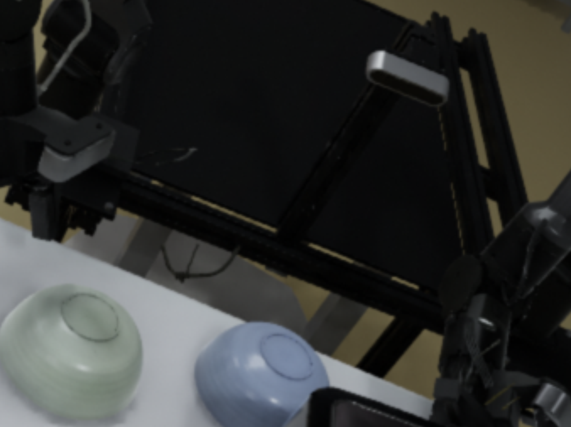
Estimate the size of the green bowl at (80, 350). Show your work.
Real size ≈ 12.5 cm
Opposite edges: (23, 301), (127, 404)
Size in the image = √((127 - 23)² + (404 - 301)²) = 146 px
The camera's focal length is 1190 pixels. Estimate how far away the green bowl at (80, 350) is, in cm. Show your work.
Depth = focal length · real size / size in the image = 1190 · 12.5 / 146 = 101.9 cm
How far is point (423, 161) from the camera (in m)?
1.67
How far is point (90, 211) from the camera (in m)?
1.25
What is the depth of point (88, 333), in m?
0.99
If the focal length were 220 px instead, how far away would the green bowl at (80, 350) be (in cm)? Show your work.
Depth = focal length · real size / size in the image = 220 · 12.5 / 146 = 18.8 cm
